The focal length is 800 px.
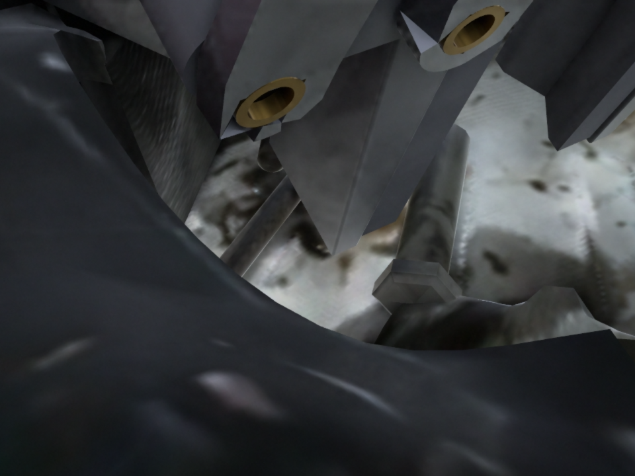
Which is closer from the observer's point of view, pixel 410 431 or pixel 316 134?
pixel 410 431

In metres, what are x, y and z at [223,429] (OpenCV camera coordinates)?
(-0.006, 0.013, 0.054)

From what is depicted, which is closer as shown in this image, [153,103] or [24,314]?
[24,314]

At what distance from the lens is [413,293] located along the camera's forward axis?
0.422 ft

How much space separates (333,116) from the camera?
9.9cm

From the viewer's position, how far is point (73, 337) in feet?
0.210

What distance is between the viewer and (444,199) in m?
0.141

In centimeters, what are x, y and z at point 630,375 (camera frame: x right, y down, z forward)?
(2.8, 1.2, 7.0)

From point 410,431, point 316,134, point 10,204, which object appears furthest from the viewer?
point 316,134

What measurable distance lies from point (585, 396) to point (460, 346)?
5.1cm

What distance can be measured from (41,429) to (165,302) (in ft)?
0.072

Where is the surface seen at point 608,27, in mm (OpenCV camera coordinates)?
(45, -33, 124)

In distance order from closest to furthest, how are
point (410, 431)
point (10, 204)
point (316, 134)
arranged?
1. point (410, 431)
2. point (10, 204)
3. point (316, 134)

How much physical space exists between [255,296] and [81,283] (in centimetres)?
1.7

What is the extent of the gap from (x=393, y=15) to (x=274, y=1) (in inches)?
0.76

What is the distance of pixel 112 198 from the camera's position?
8.6 centimetres

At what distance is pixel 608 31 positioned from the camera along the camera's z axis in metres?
0.124

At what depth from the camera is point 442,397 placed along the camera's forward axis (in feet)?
0.220

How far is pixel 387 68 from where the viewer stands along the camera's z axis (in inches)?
3.08

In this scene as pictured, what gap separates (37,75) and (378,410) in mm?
63

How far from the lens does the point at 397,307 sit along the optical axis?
13.2cm
